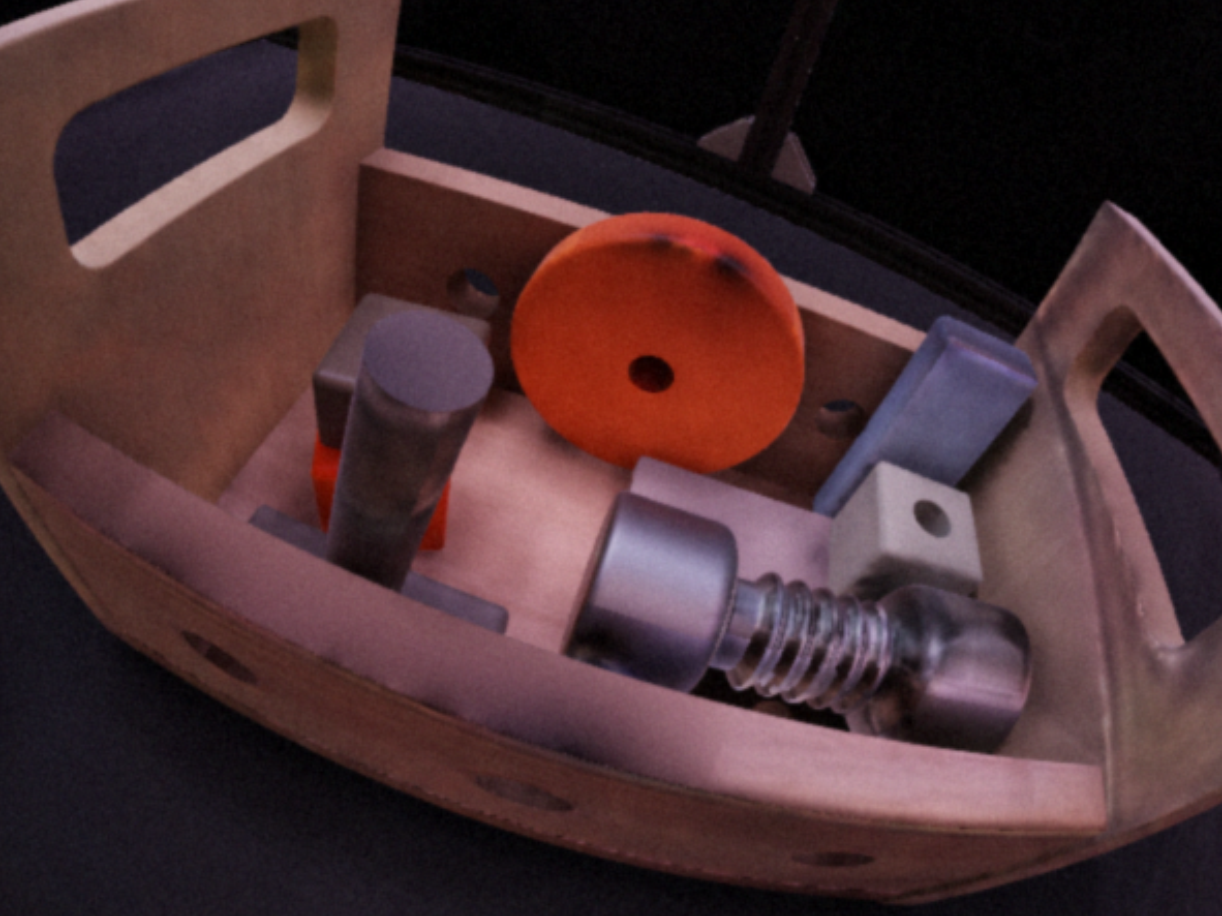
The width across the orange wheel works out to 7 centimetres.
